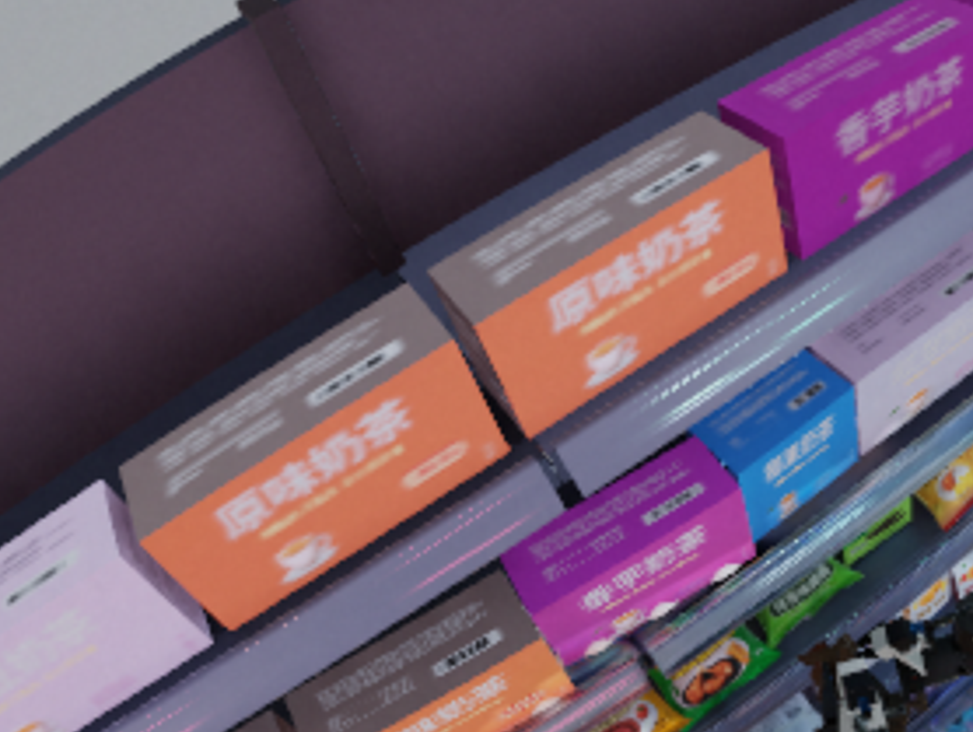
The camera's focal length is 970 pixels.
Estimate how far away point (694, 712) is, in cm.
125.1
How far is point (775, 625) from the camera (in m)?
1.282
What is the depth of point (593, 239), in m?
0.745
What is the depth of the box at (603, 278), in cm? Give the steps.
Actual size ≈ 29.4 cm
Endpoints: (469, 359), (772, 177)
Size in pixels = √((772 − 469)² + (359 − 177)²) = 353 px
Depth = focal length × actual size / size in pixels = 970 × 29.4 / 353 = 80.8 cm
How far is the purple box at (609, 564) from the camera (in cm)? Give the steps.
Actual size ≈ 25.4 cm
Endpoints: (529, 612), (741, 487)
Size in pixels = √((741 − 529)² + (612 − 487)²) = 246 px
Depth = focal length × actual size / size in pixels = 970 × 25.4 / 246 = 100.2 cm
